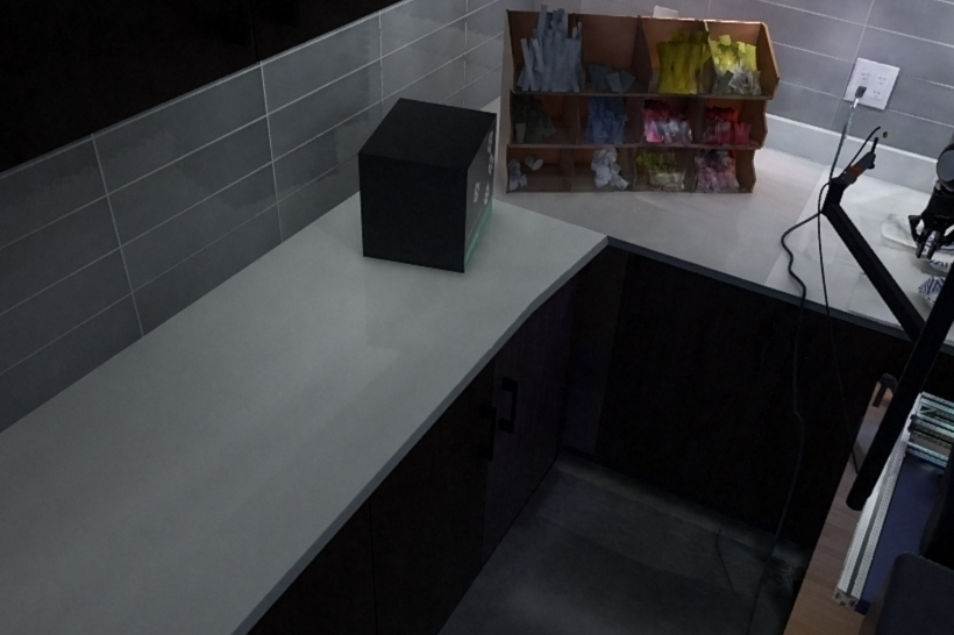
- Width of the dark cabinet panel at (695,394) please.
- Roughly 0.43 m.
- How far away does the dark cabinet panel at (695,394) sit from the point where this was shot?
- Somewhere near 2.34 m.
